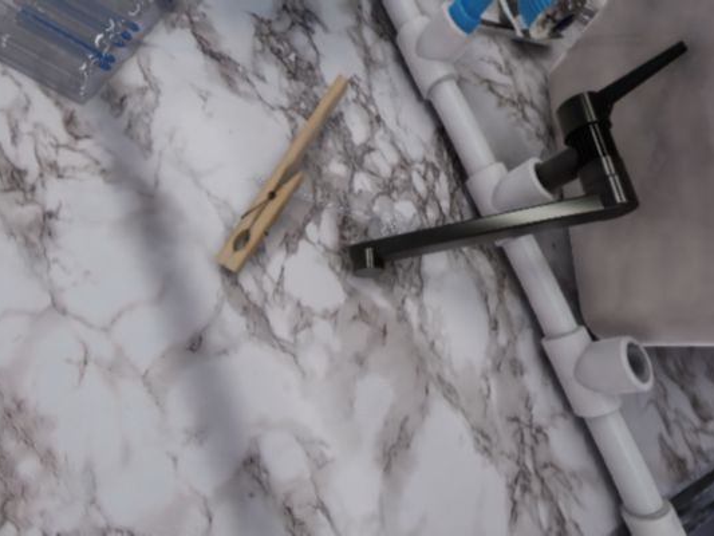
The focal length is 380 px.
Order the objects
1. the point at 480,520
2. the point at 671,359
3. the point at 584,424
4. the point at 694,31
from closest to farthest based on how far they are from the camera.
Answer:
the point at 694,31 → the point at 480,520 → the point at 584,424 → the point at 671,359

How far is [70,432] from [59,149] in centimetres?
20.0

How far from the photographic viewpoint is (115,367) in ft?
0.845

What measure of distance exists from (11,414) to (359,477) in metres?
0.228

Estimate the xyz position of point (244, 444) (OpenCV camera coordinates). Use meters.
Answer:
(-0.077, 0.120, 0.261)

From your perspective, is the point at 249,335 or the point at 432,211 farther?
the point at 432,211

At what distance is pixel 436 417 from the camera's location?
29.0cm

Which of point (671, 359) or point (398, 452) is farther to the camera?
point (671, 359)

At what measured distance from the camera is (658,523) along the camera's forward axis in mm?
269

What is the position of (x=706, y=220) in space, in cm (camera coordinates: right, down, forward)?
(20.7, -2.8, 22.5)

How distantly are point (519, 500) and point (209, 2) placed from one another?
1.585ft

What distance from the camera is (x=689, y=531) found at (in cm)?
32.1

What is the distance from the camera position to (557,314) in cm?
29.6

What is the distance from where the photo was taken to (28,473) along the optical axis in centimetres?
23.5

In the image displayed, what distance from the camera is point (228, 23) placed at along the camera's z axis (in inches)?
13.22

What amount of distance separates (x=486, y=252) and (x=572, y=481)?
0.628ft

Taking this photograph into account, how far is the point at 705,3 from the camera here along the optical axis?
0.228 m

